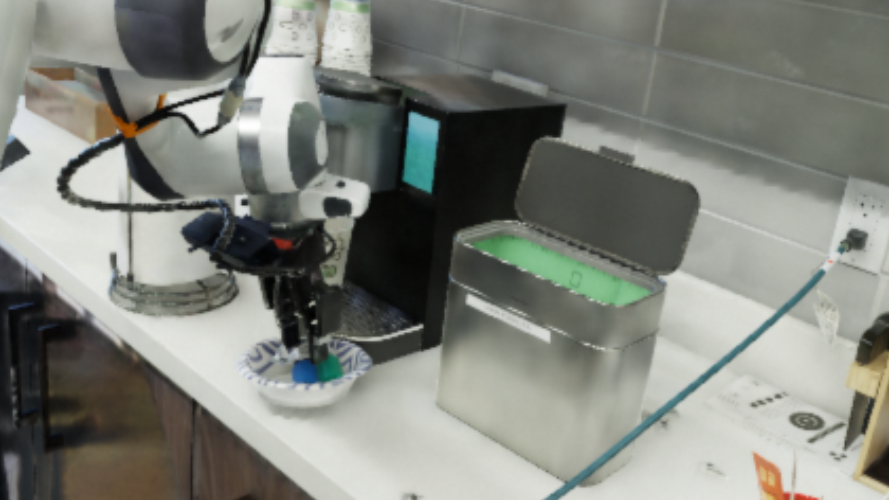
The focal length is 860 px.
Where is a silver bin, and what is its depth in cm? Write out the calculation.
Pixel: (523, 320)
Endpoints: (512, 451), (599, 146)
Span in pixels = sqrt((599 - 512)^2 + (451 - 146)^2) = 317 px
Actual span ≈ 35.9 cm
Depth = focal length * actual span / span in pixels = 860 * 35.9 / 317 = 97.4 cm
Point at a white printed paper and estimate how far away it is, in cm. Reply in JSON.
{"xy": [744, 407], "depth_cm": 113.4}
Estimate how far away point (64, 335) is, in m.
1.295
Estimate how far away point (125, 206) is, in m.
0.939
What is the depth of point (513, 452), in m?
0.968
